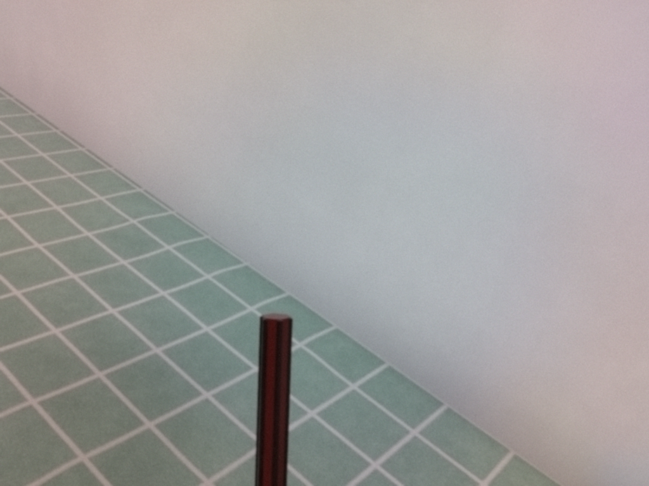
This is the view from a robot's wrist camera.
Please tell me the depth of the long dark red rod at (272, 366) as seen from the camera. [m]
0.148 metres
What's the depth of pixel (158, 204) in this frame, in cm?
55.0 centimetres
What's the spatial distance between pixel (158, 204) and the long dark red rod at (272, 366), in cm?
42.8 centimetres
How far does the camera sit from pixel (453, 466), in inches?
14.2 inches
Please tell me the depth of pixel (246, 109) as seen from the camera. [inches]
18.2 inches
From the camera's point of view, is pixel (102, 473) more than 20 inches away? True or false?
False
